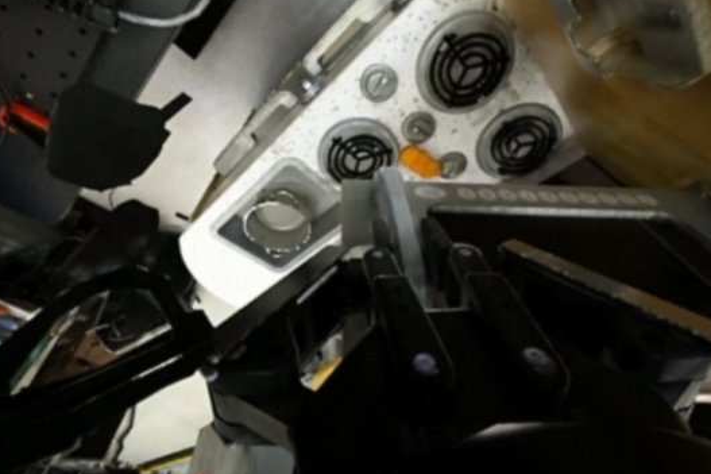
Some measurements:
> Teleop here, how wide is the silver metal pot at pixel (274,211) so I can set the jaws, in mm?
134 millimetres
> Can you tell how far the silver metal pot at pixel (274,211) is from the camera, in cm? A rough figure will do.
67 centimetres
